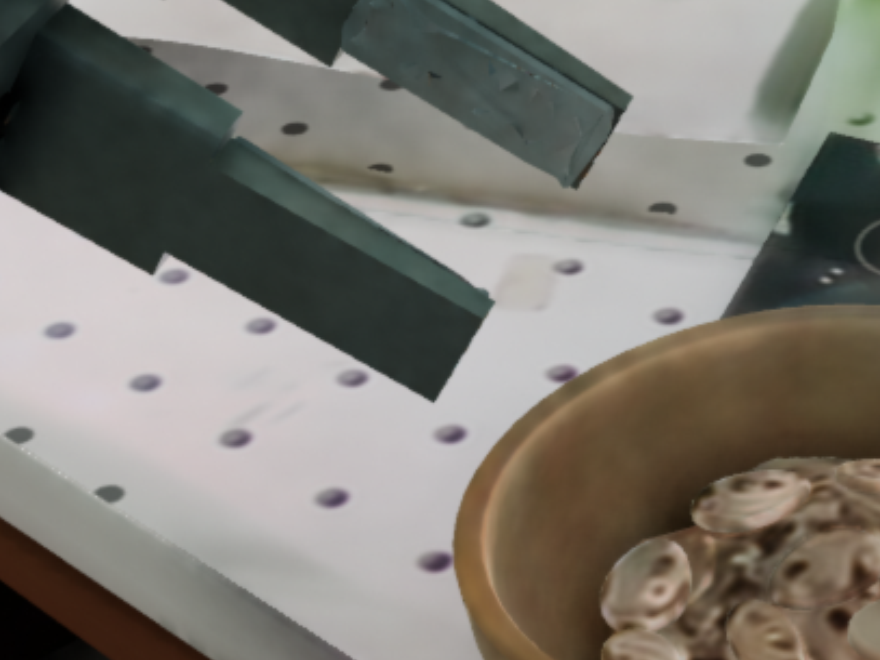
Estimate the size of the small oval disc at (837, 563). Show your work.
Actual span ≈ 1.8 cm
Opposite edges: (769, 598), (879, 543)
Apparent span = sqrt((879 - 769)^2 + (598 - 543)^2) = 123 px
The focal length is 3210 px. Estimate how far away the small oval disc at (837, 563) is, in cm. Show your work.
Distance = focal length * actual span / apparent span = 3210 * 1.8 / 123 = 47.0 cm
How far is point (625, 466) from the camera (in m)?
0.47
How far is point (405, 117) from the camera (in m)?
0.63
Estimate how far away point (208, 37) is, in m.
0.60
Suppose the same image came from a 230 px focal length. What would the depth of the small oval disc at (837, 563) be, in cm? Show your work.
Distance = focal length * actual span / apparent span = 230 * 1.8 / 123 = 3.4 cm
